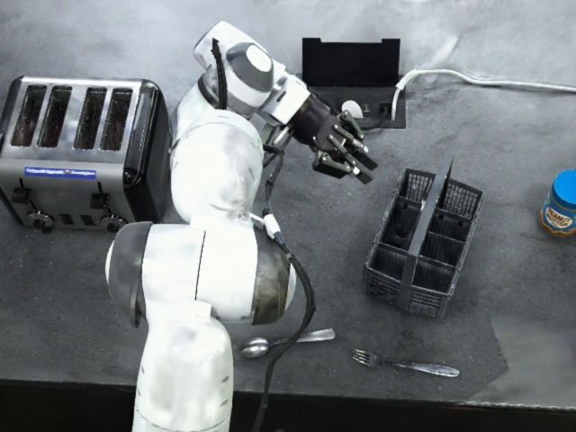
How far is the white power cable at (x=410, y=76) from where the picture was taken?

176 centimetres

Is the silver fork at (x=374, y=363) more than 110 centimetres from where the picture was taken?

yes

Next, the distance between the silver spoon at (x=249, y=349) and the white power cable at (x=410, y=76).

66 centimetres

What depth would a depth sensor at the camera report for the spot at (x=469, y=132)?

172 centimetres

In three-dimensional space, how far apart are the gray basket at (x=434, y=235) and the silver fork at (x=374, y=363)?

24 centimetres

Which is further off, the spot at (x=4, y=393) or the gray basket at (x=434, y=235)?

the spot at (x=4, y=393)

